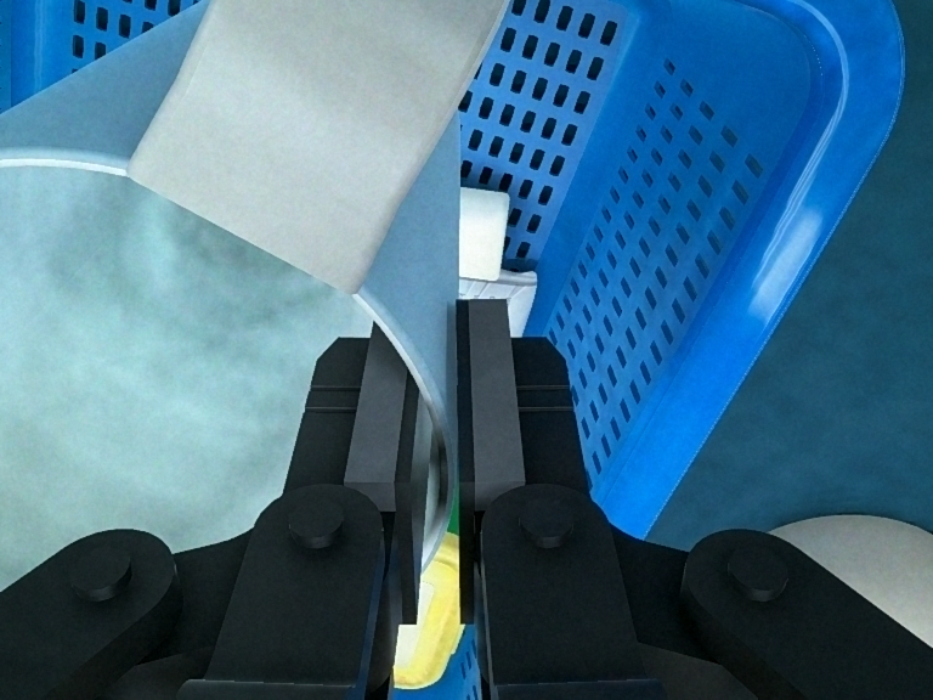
From the fingertips, the distance to the blue basket at column 835, row 56 comes to 0.129m.
